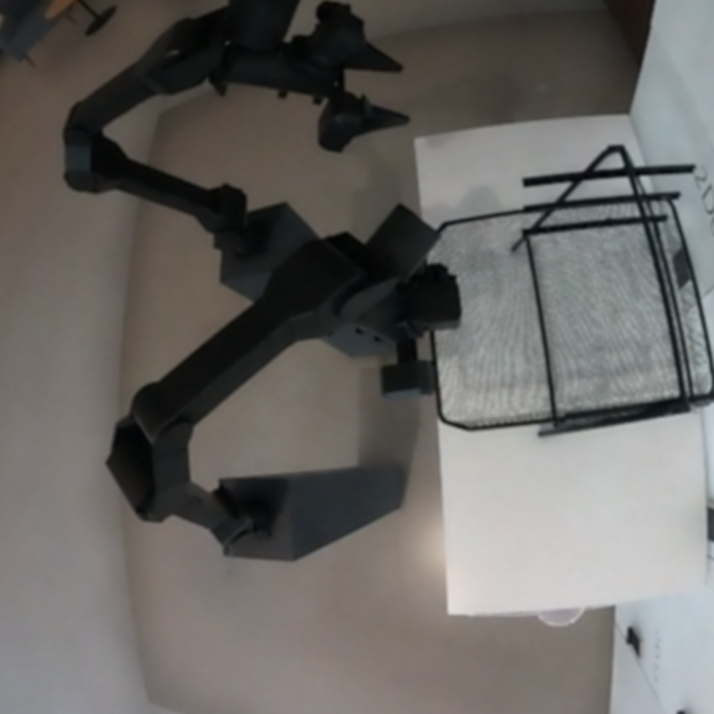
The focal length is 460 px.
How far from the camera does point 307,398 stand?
5.175 ft

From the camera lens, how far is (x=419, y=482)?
1401mm

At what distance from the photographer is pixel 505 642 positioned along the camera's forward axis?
3.970 ft

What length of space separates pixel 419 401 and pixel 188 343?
96.3 cm

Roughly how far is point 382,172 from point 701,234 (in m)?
1.334

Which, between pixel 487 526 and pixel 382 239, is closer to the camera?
pixel 382 239

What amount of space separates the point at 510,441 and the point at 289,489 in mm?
358

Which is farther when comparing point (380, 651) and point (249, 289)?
point (380, 651)

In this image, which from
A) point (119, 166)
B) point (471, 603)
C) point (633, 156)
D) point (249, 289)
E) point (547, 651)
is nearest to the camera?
point (119, 166)

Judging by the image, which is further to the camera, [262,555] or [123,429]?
[262,555]

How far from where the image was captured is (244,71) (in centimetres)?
40.4

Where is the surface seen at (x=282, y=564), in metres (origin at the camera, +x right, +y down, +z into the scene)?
(-0.268, 0.717, 1.494)

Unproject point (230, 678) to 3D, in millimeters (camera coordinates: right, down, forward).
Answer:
(-522, 1249, 1474)

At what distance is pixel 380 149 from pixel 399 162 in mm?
107

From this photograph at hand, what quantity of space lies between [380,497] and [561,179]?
95.6 centimetres

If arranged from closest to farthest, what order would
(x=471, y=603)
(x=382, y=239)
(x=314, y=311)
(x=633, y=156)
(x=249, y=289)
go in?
(x=314, y=311) < (x=382, y=239) < (x=471, y=603) < (x=633, y=156) < (x=249, y=289)

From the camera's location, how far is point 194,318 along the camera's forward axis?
180.7 centimetres

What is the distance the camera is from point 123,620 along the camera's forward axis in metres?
1.683

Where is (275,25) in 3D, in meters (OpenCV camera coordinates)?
(-0.081, -0.305, 0.350)

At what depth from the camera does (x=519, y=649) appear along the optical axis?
3.903 feet

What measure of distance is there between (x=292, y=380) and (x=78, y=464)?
4.015 feet

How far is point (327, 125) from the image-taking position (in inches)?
16.59

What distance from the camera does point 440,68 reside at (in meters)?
1.680
